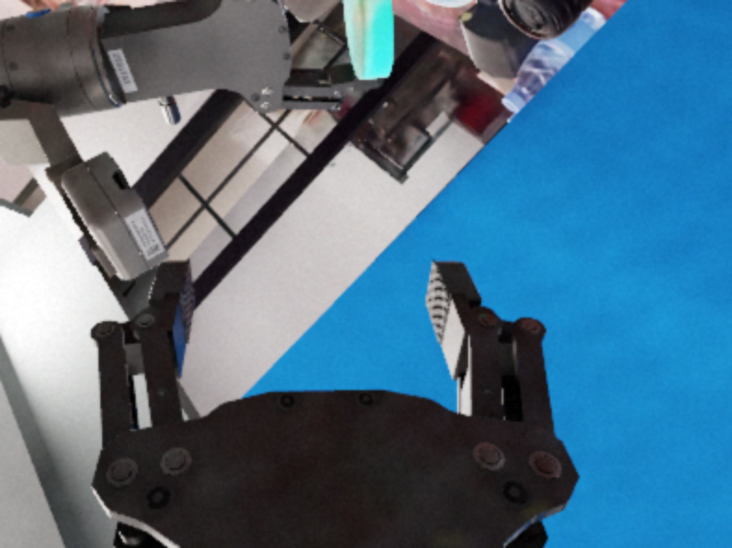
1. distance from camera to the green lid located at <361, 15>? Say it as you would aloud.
two hundred seventy-five millimetres
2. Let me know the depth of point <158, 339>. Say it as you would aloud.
one hundred thirty-three millimetres
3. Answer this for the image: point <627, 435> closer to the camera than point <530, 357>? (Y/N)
N
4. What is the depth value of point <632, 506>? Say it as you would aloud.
three hundred fifty-six millimetres
